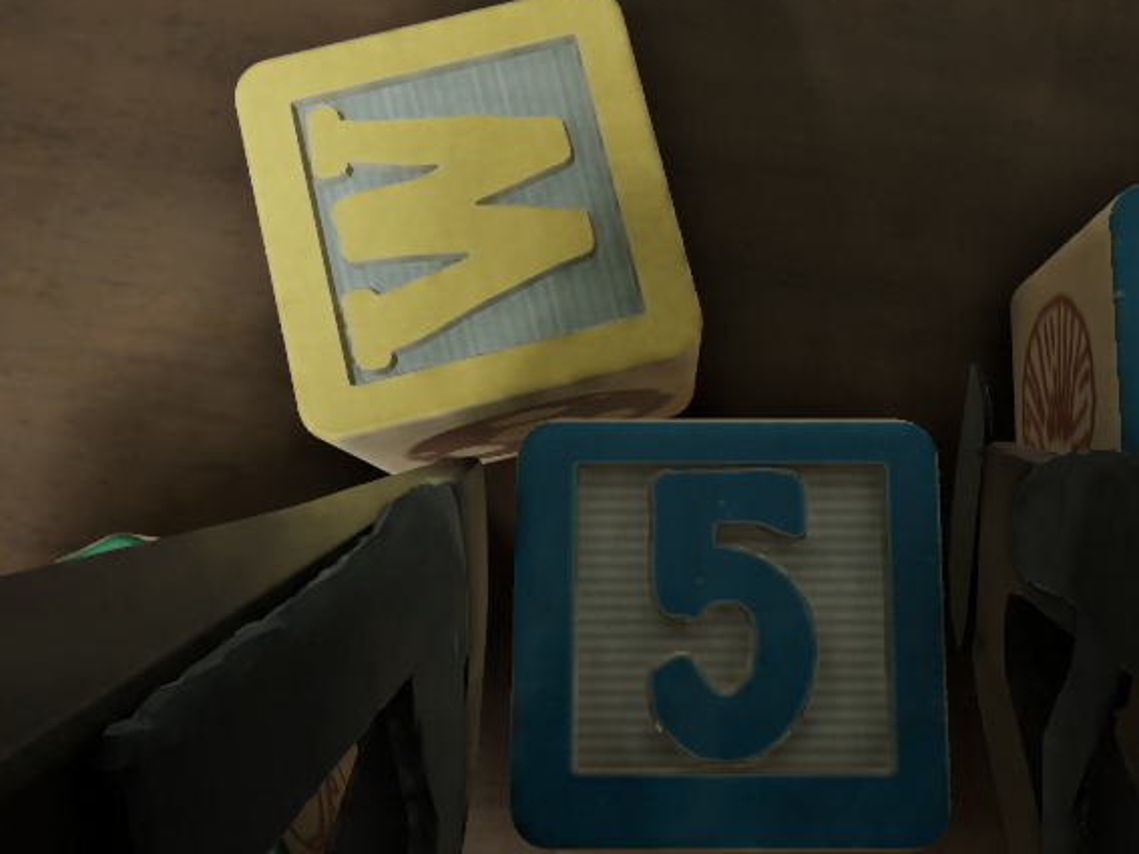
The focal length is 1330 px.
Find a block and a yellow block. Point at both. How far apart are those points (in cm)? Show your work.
Block: at (700, 563), depth ≈ 9.4 cm
Yellow block: at (461, 185), depth ≈ 9.9 cm
Difference across the image ≈ 3.3 cm
Depth difference = 9.9 - 9.4 = 0.5 cm
Distance = √(difference across the image² + depth difference²) = √(3.3² + 0.5²) = 3.3 cm
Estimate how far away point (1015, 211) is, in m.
0.130
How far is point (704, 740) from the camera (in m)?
0.092
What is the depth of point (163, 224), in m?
0.130
